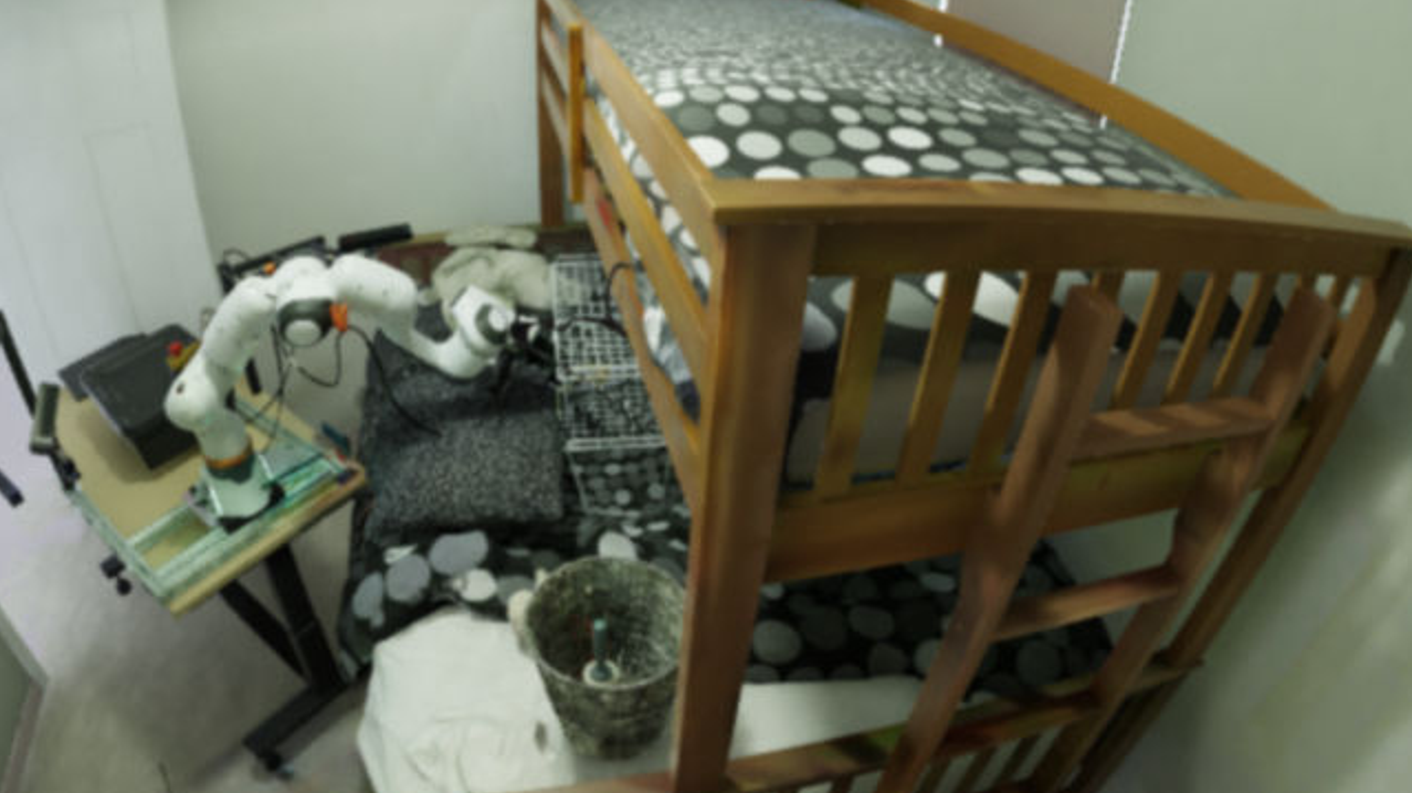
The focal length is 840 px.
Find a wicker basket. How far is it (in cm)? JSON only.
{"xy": [635, 712], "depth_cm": 127.5}
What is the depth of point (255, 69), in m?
2.287
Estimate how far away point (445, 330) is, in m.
2.496
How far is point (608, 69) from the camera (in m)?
1.183
